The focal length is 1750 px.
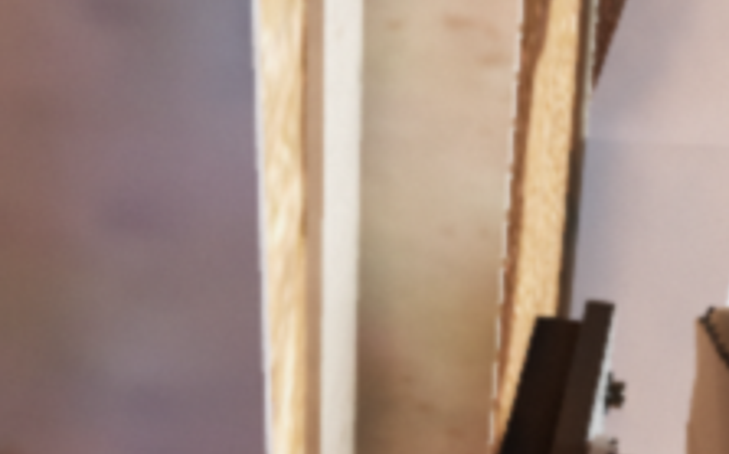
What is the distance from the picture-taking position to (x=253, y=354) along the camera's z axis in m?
0.06

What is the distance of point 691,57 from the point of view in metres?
0.69

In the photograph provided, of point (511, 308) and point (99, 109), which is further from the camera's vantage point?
point (511, 308)

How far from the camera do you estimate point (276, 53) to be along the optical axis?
0.677 feet

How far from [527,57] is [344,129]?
0.25m

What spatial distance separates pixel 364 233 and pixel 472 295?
0.060ft

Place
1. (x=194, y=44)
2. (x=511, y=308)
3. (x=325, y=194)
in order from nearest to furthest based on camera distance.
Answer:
(x=194, y=44) → (x=325, y=194) → (x=511, y=308)

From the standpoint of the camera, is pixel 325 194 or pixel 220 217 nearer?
pixel 220 217

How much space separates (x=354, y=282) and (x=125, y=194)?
0.20 meters

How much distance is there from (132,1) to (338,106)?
174 millimetres

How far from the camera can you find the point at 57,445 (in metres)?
0.07

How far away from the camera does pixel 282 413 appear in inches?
9.21

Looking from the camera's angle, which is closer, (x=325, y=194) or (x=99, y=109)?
(x=99, y=109)

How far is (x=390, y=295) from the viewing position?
0.26 metres

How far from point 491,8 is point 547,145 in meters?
0.34

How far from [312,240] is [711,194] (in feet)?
1.48

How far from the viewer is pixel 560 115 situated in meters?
0.61

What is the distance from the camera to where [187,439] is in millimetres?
64

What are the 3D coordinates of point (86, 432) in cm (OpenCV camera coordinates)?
(-1.0, 0.8, 6.4)

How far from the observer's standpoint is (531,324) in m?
0.60

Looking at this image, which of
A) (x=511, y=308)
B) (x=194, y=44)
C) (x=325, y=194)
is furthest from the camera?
(x=511, y=308)

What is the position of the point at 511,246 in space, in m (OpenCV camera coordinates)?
(0.042, 0.006, 0.500)

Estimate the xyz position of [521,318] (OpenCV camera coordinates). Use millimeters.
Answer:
(50, 29, 559)
